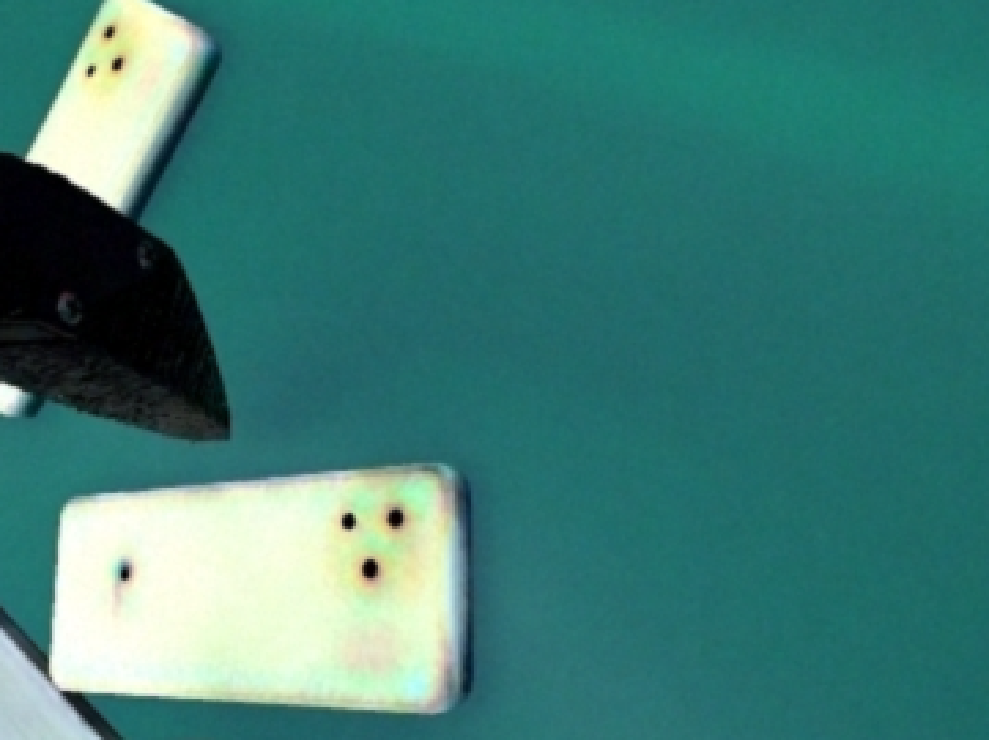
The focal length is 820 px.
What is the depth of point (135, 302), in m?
0.142
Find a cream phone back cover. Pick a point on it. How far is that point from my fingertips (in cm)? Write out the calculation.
Where the fingertips would meet: pixel (220, 587), depth ≈ 19.4 cm
Cream phone back cover: pixel (335, 623), depth ≈ 17.1 cm
Ahead = object depth − fingertip depth = 17.1 − 19.4 = -2.3 cm
Right of the fingertips ≈ 3.3 cm
Down from the fingertips ≈ 0.4 cm
Distance = √(ahead² + right² + down²) = √((-2.3)² + 3.3² + 0.4²) = 4.0 cm
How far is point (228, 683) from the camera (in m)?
0.182
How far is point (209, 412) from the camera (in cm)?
17.1
